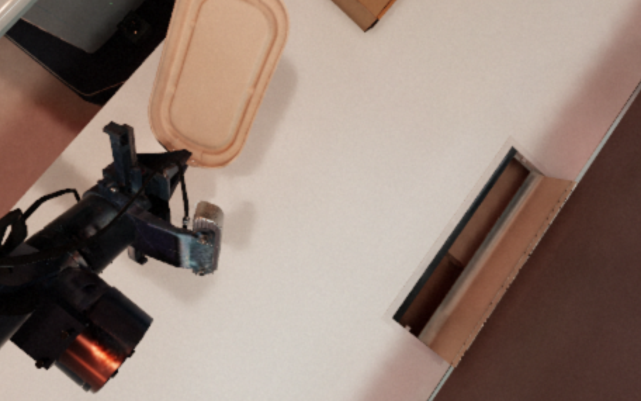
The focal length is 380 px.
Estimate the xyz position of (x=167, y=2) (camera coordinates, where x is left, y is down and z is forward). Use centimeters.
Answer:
(48.1, -62.1, 107.7)

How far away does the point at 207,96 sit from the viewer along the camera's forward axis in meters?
0.38

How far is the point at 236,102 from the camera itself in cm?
37.8

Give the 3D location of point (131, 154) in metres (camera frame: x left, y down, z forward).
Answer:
(0.161, -0.040, 0.302)

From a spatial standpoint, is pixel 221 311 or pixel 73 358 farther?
pixel 221 311

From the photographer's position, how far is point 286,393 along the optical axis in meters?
0.63

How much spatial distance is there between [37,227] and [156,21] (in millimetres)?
823

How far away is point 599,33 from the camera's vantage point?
735mm

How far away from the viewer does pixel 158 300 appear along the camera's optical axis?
1.859 feet

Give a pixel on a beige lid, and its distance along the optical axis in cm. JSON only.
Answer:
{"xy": [225, 20], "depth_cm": 35.7}

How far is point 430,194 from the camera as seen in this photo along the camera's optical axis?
0.67 metres

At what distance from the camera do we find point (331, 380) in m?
0.65

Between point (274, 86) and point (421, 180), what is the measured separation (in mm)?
294

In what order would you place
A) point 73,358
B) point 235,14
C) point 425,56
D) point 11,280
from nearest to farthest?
point 11,280, point 73,358, point 235,14, point 425,56

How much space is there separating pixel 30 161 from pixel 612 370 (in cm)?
146.5

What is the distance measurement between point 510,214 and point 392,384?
361 mm

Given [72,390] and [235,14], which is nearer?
[235,14]

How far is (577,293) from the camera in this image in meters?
0.59
